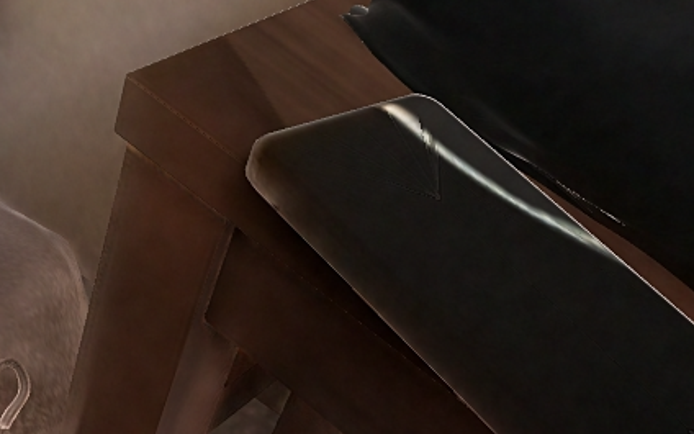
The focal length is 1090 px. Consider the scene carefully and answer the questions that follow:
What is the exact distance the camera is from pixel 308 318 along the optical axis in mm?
332

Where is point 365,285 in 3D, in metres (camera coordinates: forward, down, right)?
(0.277, 0.018, 0.005)

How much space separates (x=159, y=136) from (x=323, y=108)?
5.2cm

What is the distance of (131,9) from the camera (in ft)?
2.32

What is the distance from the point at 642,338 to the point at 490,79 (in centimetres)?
12.4

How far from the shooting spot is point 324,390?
1.115 feet

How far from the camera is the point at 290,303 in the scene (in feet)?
1.10

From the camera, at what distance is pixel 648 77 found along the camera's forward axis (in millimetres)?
370

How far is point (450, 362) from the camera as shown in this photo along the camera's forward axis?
0.862 feet

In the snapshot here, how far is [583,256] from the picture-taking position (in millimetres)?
306

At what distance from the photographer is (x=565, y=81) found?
376mm

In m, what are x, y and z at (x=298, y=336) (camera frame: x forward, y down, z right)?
(0.337, 0.037, -0.015)

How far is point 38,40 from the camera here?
760mm

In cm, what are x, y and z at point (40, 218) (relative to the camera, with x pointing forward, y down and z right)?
(84.1, 0.1, -23.8)
